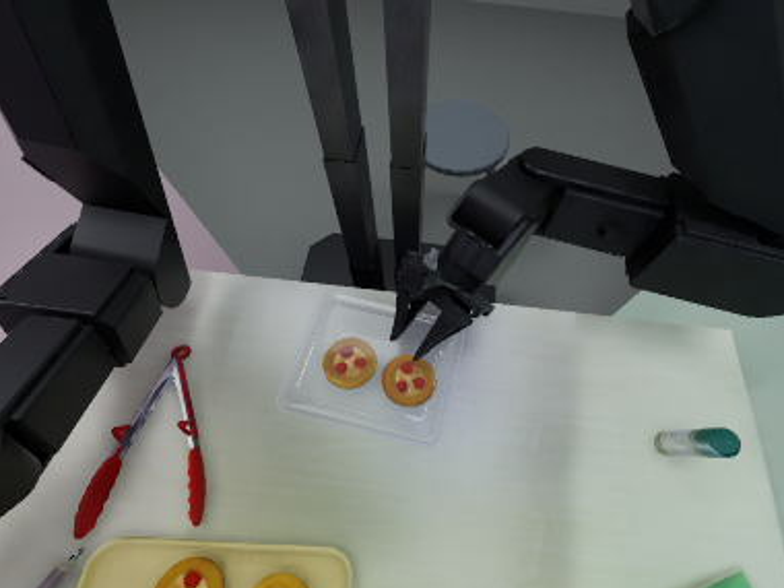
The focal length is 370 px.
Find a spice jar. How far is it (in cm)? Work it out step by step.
Pixel: (679, 442)
Edges: (654, 443), (693, 443)
Size in pixels = 693 - 654 = 39 px
Real size ≈ 5.1 cm
Depth = focal length * real size / size in pixels = 370 * 5.1 / 39 = 48.4 cm
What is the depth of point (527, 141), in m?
1.794
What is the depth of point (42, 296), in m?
0.349
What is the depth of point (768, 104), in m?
0.254
